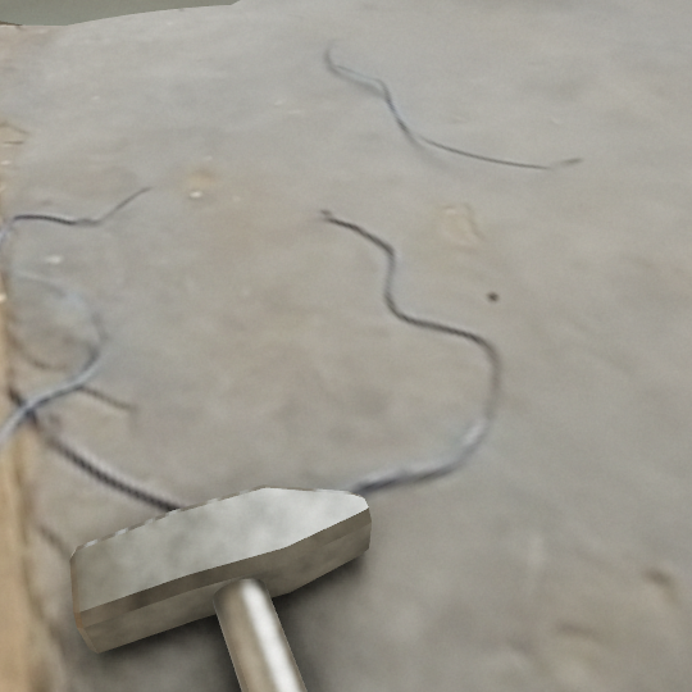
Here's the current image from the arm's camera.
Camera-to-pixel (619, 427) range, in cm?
26 centimetres.
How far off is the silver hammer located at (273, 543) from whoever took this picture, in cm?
20 centimetres.
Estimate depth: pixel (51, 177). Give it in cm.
36 centimetres.
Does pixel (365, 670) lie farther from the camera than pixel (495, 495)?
No.
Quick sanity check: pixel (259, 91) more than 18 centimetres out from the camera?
Yes.
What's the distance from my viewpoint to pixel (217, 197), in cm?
35 centimetres.
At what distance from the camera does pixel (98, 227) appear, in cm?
33 centimetres.
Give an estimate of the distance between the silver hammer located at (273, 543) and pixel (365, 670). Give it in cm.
4 centimetres.
